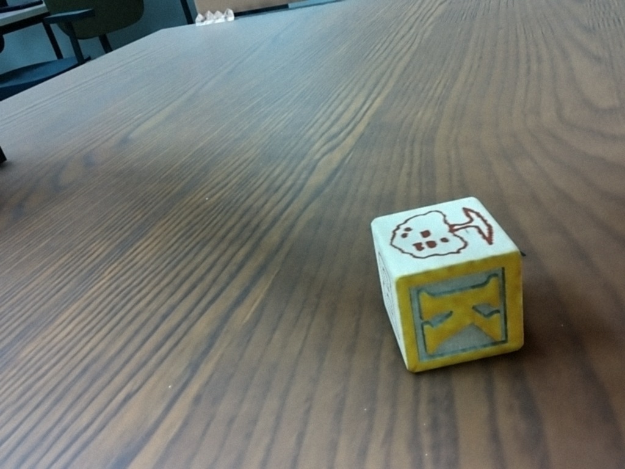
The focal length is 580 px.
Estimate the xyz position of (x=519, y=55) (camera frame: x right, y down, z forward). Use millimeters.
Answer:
(133, -115, 373)

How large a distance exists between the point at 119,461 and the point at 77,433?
18mm

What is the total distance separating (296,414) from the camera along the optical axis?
14.2 centimetres

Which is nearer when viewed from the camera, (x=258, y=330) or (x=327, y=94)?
(x=258, y=330)

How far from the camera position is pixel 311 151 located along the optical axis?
29.8cm

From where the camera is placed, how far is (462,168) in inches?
9.61

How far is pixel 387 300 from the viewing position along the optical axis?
15.9 cm

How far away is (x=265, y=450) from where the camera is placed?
0.134 meters

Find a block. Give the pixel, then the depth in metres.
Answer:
(455, 300), 0.136 metres

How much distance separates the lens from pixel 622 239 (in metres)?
0.178

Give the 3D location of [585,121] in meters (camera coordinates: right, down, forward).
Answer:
(0.123, -0.051, 0.262)

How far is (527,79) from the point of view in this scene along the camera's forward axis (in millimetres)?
330

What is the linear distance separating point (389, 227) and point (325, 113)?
21.0cm

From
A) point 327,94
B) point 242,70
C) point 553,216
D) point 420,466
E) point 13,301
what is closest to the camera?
point 420,466

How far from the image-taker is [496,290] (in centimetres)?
13.6

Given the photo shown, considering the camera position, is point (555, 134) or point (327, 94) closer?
point (555, 134)

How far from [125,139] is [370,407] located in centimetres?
30.1

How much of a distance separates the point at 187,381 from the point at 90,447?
0.094 feet
